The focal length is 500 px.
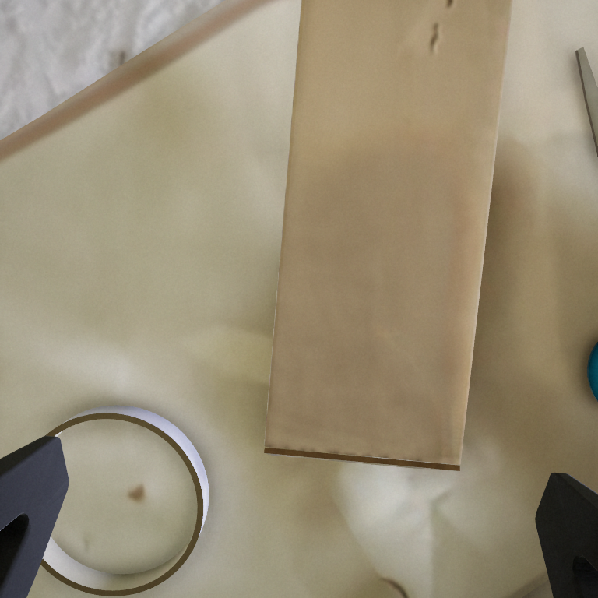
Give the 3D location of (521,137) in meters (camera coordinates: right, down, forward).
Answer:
(0.093, -0.068, 0.212)

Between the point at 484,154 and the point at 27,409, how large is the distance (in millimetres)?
212

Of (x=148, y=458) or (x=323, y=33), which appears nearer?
(x=323, y=33)

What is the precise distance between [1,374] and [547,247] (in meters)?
0.24

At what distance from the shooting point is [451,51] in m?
0.15

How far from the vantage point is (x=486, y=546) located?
225mm

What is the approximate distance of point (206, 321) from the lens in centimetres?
22.0

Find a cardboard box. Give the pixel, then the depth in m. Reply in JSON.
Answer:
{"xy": [364, 265], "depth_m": 0.156}

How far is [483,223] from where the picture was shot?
6.07 inches

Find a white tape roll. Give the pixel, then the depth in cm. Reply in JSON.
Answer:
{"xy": [84, 578], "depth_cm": 22.1}

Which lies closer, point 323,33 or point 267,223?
point 323,33

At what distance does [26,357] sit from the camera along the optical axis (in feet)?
0.73

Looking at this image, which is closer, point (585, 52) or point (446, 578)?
point (585, 52)

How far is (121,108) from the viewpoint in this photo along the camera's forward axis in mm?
214

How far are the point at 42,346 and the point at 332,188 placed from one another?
151 millimetres

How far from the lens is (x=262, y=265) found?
21.8 centimetres

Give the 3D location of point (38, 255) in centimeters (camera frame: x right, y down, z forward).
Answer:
(-11.3, -1.9, 22.0)

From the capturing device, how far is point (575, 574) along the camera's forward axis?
3.59 inches

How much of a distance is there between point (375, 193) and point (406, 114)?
0.082 feet
